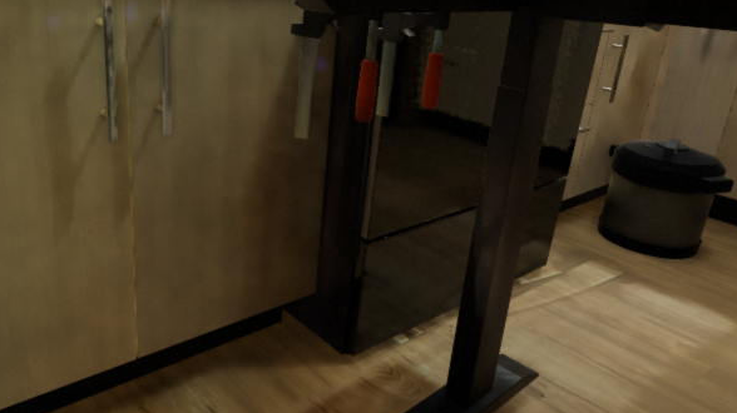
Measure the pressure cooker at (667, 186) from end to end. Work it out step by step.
Physical size ≈ 35.6 cm
Edges: (657, 257), (675, 139)
Size in pixels = √((675 − 657)² + (257 − 139)²) = 119 px
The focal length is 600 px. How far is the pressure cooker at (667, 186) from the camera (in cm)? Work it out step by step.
Depth = focal length × physical size ÷ size in pixels = 600 × 35.6 ÷ 119 = 179.5 cm
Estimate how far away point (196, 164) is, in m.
0.991
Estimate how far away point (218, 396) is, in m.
1.118
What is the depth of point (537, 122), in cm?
87.5
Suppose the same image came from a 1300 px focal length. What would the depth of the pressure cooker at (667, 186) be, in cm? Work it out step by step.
Depth = focal length × physical size ÷ size in pixels = 1300 × 35.6 ÷ 119 = 388.9 cm
